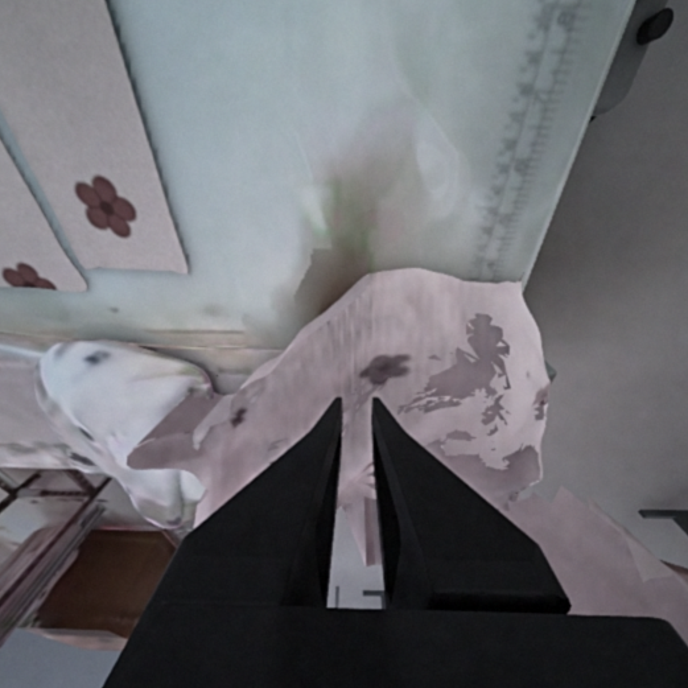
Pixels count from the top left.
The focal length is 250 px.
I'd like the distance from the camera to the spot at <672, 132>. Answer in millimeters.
roughly 670 millimeters
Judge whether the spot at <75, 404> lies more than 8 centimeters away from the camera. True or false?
true
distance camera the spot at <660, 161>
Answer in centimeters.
roughly 70.8 centimeters
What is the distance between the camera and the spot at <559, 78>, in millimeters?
roughly 105 millimeters
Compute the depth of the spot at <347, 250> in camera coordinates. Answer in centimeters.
roughly 15.1 centimeters
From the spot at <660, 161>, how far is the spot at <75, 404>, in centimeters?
roughly 139.8 centimeters
